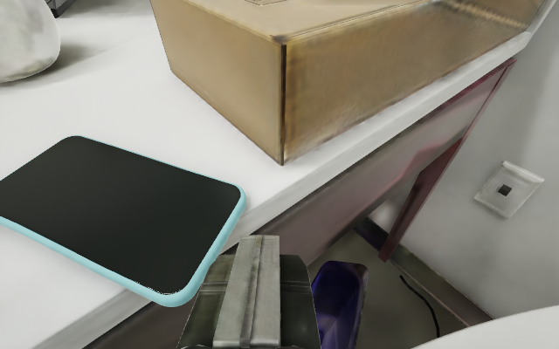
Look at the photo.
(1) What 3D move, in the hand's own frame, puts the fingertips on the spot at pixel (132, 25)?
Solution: 20.9 centimeters left, 15.2 centimeters up, 35.4 centimeters forward
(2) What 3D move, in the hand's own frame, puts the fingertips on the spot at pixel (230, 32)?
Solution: 2.3 centimeters left, 8.5 centimeters up, 9.4 centimeters forward
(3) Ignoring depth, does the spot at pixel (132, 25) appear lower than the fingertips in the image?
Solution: No
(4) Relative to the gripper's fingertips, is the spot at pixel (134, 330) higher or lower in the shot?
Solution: Lower
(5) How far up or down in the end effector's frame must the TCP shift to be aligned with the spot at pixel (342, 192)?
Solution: 3.3 centimeters down
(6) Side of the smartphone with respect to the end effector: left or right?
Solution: Left
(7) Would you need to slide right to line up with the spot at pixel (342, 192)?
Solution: Yes
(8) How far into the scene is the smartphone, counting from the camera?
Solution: 13.2 centimeters
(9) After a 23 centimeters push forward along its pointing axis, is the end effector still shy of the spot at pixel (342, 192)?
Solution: No
